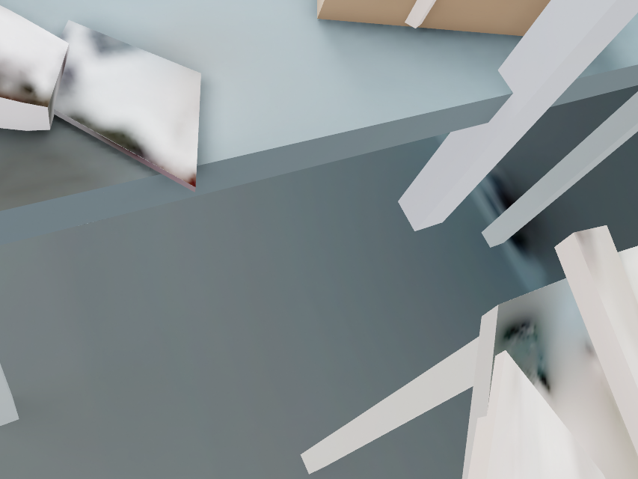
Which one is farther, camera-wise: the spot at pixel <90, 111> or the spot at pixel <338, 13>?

spot at pixel <338, 13>

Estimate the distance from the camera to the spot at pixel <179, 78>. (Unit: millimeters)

442

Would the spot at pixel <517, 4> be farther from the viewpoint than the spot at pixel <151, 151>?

Yes.

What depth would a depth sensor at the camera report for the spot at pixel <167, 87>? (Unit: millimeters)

435

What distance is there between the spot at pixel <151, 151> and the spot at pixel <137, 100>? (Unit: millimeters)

40

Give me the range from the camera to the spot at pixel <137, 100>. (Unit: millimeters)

423

